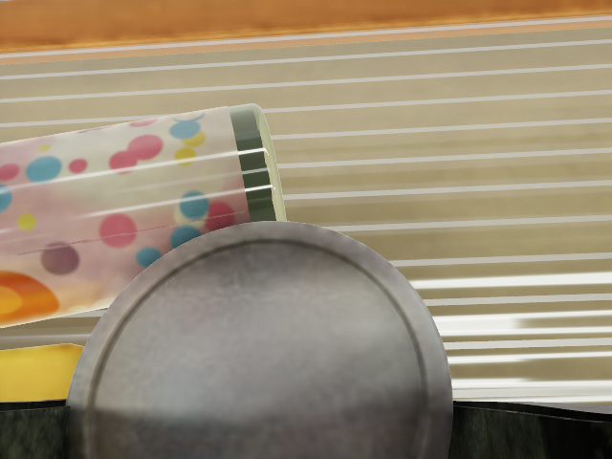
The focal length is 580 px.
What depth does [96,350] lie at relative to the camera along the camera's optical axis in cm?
9.6

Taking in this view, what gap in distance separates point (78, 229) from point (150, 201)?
0.55 inches

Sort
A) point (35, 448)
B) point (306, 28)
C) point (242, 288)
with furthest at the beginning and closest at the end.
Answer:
point (306, 28), point (242, 288), point (35, 448)

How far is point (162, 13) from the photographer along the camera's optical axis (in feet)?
0.610

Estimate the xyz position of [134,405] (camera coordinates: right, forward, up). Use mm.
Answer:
(-27, 92, -28)

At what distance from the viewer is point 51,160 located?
0.111 m

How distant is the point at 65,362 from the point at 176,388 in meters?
0.043

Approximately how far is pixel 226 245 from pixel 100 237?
0.95 inches

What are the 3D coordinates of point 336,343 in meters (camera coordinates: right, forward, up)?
(0.005, 0.095, -0.019)

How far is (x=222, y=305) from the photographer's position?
0.100m

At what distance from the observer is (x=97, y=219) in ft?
0.354

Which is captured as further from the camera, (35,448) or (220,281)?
(220,281)

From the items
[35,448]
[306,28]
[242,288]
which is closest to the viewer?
[35,448]

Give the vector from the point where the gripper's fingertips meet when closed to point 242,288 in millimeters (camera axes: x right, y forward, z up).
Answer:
(-3, 2, 18)

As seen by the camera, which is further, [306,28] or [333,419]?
[306,28]

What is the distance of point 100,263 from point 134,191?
1.5 centimetres

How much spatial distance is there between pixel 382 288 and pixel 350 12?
11.4 centimetres

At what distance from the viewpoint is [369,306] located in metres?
0.097

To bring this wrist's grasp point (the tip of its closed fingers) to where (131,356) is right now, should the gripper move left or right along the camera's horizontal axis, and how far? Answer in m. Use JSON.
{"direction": "left", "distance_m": 0.021}

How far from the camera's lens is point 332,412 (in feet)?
0.292

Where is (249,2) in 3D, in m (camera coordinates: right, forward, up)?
(-0.018, 0.185, 0.072)

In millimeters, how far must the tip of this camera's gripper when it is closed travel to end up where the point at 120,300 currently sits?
29

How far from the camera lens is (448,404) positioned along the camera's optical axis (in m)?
0.087

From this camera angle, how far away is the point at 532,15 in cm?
17.9

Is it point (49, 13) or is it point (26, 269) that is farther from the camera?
point (49, 13)

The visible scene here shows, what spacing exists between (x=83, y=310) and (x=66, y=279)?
0.49 inches

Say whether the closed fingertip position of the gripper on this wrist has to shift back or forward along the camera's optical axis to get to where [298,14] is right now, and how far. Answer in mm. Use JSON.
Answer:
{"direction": "forward", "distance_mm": 83}
